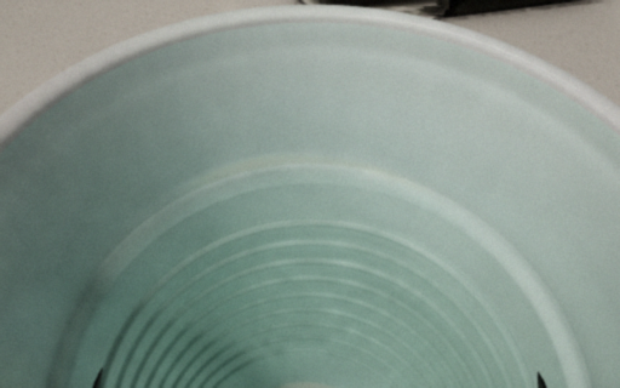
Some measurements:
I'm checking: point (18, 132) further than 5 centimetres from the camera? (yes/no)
Yes.
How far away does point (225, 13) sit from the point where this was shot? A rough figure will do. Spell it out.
Nine centimetres.
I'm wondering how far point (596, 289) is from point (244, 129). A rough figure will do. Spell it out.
Six centimetres.
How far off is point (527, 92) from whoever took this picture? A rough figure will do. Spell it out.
Nine centimetres.
